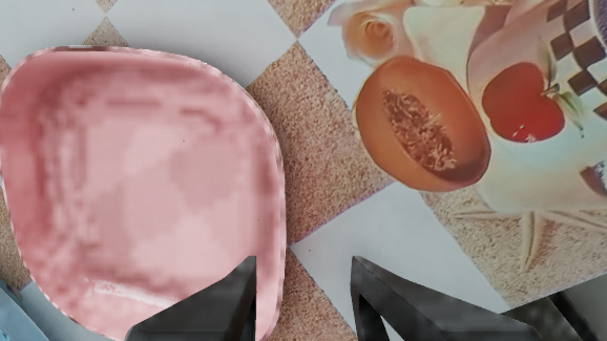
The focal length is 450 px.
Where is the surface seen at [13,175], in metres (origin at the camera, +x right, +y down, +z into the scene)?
(-0.143, 0.003, 0.211)

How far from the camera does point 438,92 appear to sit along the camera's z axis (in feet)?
0.530

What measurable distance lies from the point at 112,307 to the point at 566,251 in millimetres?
210

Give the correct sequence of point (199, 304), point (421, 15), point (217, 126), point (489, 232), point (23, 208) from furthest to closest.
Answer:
point (23, 208) → point (217, 126) → point (489, 232) → point (421, 15) → point (199, 304)

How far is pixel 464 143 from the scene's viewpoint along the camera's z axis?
16.5cm

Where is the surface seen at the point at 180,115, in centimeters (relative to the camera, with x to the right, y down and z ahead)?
(-5.6, -2.5, 19.9)

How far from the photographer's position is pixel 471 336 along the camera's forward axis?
86 mm

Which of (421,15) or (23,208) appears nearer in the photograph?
(421,15)

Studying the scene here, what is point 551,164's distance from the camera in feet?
0.521

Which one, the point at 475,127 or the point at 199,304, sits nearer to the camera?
the point at 199,304

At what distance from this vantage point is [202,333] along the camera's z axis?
3.26 inches

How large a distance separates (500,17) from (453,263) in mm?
94

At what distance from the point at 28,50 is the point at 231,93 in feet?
0.378

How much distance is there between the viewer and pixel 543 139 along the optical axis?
15.6 centimetres

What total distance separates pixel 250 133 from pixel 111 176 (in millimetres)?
82

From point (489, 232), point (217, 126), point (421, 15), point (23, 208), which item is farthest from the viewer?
point (23, 208)

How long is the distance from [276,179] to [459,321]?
0.110m

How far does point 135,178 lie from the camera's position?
218mm

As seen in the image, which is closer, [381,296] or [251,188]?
[381,296]

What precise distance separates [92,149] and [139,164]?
0.027 m

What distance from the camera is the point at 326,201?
0.194 meters

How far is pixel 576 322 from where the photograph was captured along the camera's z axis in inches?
26.22

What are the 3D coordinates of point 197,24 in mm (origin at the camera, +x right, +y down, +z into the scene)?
(-45, -62, 185)
